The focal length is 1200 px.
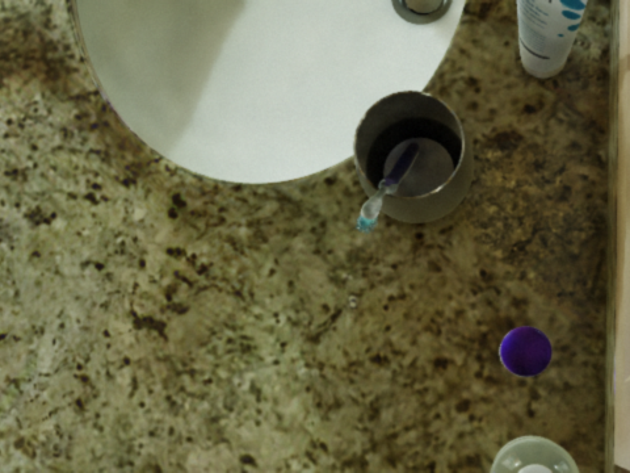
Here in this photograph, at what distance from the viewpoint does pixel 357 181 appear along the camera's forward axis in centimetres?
95.8

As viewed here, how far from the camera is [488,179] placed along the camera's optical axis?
0.942m

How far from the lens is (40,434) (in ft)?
3.181

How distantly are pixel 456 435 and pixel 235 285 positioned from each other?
21.0cm

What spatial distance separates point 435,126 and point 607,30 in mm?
156

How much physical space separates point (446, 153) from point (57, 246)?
1.081 ft

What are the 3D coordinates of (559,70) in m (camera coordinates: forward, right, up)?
(0.939, 0.191, 0.130)

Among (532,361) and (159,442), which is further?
(159,442)

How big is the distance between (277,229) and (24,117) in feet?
0.791

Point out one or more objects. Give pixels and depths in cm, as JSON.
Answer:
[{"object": "toothbrush", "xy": [376, 202], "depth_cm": 78.4}]

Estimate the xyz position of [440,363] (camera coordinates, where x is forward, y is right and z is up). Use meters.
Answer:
(0.927, 0.097, -0.098)

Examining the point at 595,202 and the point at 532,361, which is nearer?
the point at 532,361

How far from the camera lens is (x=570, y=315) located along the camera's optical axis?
91.7cm

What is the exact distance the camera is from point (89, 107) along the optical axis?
1004mm

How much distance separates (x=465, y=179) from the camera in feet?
2.852

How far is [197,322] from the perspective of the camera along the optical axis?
96.2cm

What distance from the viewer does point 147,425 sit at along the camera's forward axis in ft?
3.138

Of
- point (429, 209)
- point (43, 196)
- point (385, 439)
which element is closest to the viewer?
point (429, 209)
